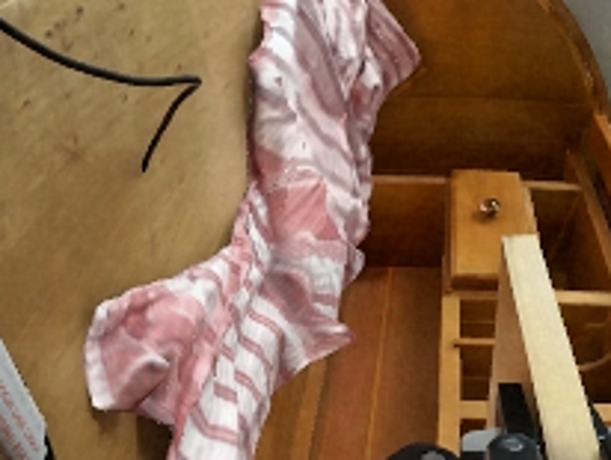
Q1. From the camera, how far is the striped red cloth near (336, 31)? Report lengths in centimetres. Digits only.
A1. 59.0

Q2. What distance separates the spot at (143, 354) from the camera? Report lengths in centimetres. Digits only.
A2. 22.8

Q3. Measure the spot at (262, 336) to the striped red cloth near (336, 31), straight line. Report lengths in centimetres. Digits only.
A3. 35.7

